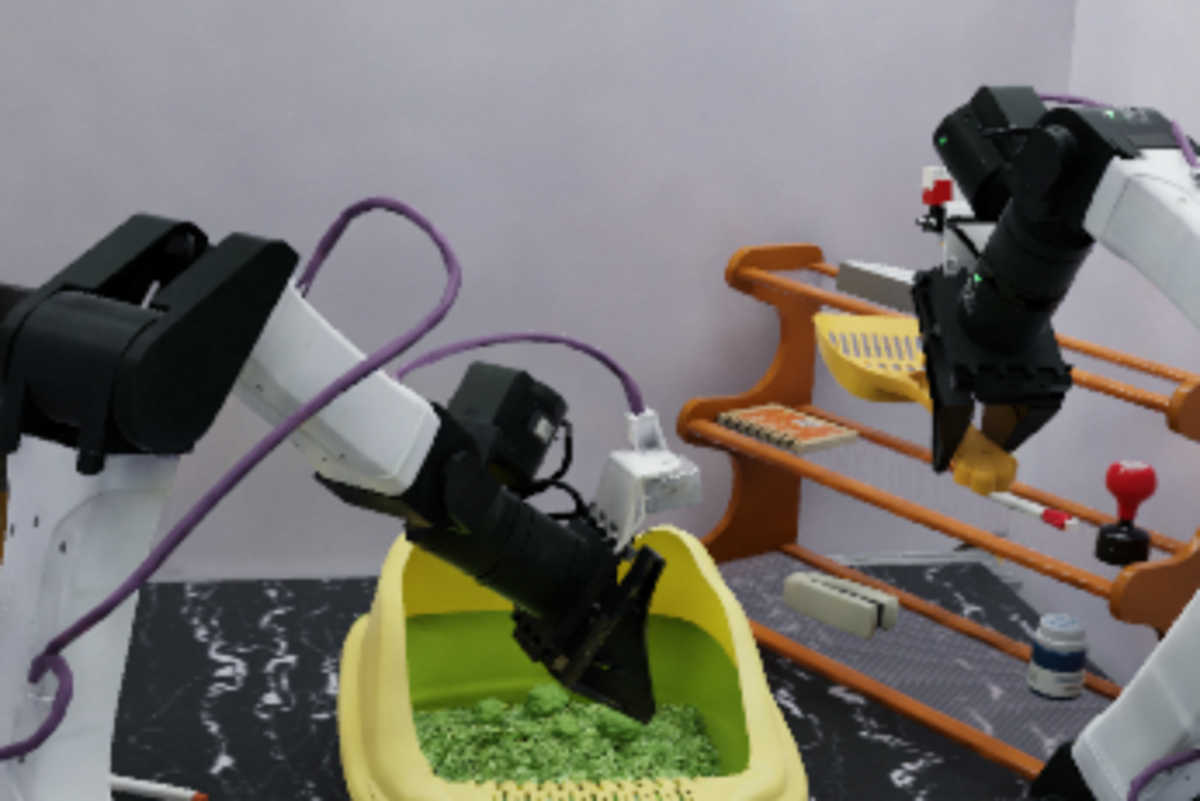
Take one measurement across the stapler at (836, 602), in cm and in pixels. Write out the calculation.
Actual size ≈ 10.5 cm
Endpoints: (783, 585), (897, 623)
Apparent size = √((897 − 783)² + (623 − 585)²) = 120 px
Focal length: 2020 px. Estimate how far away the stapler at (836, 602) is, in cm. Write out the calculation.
Depth = focal length × actual size / apparent size = 2020 × 10.5 / 120 = 176.8 cm
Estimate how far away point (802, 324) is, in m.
1.848
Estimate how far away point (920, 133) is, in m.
1.901
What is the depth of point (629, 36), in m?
1.773
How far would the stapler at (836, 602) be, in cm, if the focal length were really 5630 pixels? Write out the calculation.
Depth = focal length × actual size / apparent size = 5630 × 10.5 / 120 = 492.6 cm
